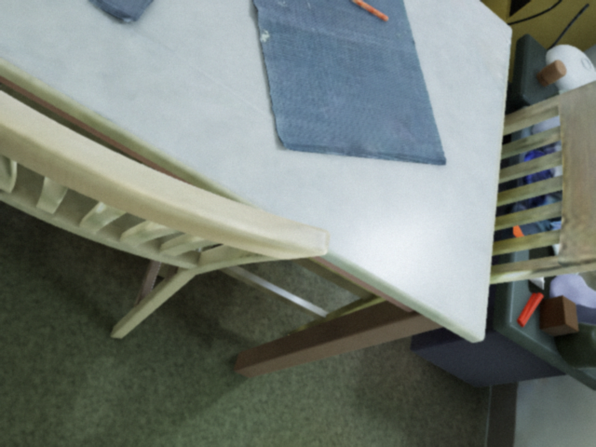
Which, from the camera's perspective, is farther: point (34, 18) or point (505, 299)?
point (505, 299)

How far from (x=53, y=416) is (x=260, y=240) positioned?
867 mm

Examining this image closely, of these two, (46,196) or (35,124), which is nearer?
(35,124)

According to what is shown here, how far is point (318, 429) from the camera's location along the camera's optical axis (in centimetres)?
147.5

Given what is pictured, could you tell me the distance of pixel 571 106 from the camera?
3.570ft

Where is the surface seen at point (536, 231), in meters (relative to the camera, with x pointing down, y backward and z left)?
(0.022, -1.543, -0.669)

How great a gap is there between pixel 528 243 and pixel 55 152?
0.826 metres

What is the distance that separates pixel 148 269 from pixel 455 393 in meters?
1.120

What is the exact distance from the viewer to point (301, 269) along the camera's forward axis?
1.626 metres

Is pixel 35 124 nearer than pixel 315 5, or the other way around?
pixel 35 124

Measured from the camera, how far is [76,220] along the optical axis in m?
0.775

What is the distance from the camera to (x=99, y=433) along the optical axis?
1.195 metres

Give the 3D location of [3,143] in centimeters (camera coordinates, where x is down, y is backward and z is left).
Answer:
(-7.0, -48.4, 25.9)

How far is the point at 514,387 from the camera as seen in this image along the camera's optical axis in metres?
1.773

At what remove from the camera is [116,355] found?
1.270 m

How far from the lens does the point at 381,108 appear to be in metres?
0.884

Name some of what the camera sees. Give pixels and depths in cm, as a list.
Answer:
- chair (577, 115): 107.0 cm
- brown box (555, 310): 138.1 cm

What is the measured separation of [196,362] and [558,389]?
107.7 cm
